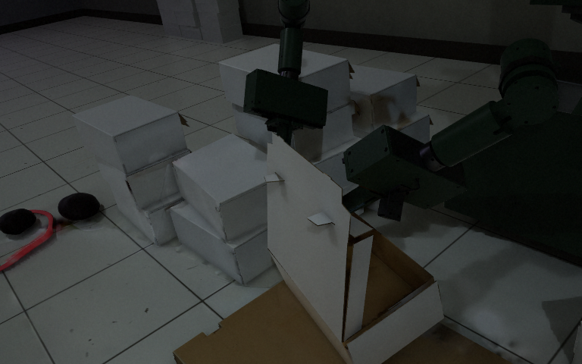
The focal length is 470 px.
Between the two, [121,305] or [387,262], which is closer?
[387,262]

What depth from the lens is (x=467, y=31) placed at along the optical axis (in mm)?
2295

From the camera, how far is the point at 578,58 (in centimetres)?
196.7

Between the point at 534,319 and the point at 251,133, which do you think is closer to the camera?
the point at 534,319

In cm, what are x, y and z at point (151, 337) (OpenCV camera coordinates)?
(-29.0, 32.5, 99.1)

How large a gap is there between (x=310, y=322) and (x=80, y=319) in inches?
21.12

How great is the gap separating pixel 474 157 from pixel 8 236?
1335 mm

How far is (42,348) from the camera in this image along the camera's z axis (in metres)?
1.006

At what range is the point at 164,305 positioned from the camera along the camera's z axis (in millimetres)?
1074

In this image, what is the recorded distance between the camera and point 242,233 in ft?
3.572

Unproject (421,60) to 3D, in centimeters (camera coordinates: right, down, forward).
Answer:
(67.8, -63.1, 246.4)

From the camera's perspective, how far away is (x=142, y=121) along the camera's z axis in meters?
1.216

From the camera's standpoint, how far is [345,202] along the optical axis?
67.9 cm

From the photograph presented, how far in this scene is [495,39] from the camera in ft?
7.240

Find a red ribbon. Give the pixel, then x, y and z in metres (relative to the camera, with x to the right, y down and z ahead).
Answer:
[17,256], at (-0.751, 0.205, 1.305)

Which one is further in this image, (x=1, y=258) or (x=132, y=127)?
(x=1, y=258)

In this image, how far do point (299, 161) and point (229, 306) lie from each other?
1.472 ft

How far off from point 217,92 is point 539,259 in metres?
1.794
